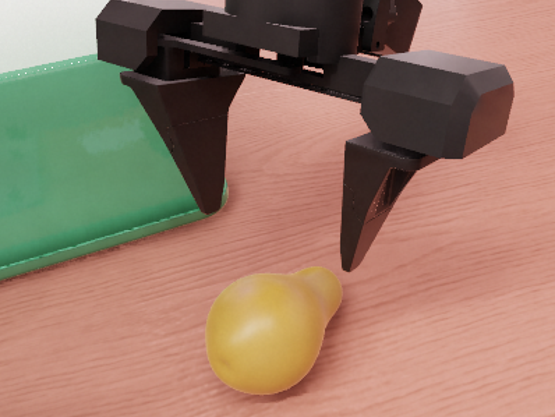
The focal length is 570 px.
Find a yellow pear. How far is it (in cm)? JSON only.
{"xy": [286, 315], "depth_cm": 28.3}
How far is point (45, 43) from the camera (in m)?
0.365
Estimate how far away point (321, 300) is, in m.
0.318
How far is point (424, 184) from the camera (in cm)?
44.8
